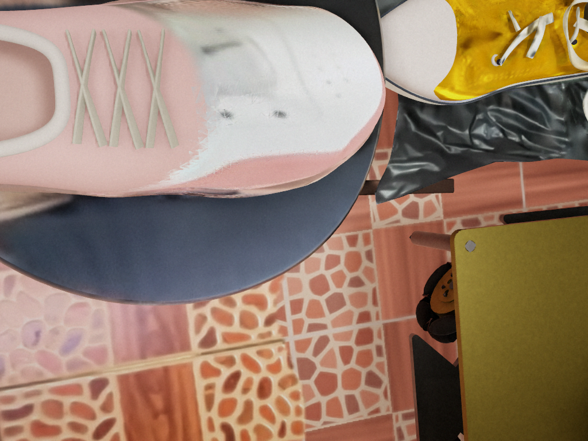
### distance camera point 515,429
around 640 millimetres

### Report the depth value at point 241,273.
around 388 millimetres

### I'd like the distance from the camera to point 54,286.
around 365 millimetres

### Depth estimate for point 156,270, please.
around 375 millimetres

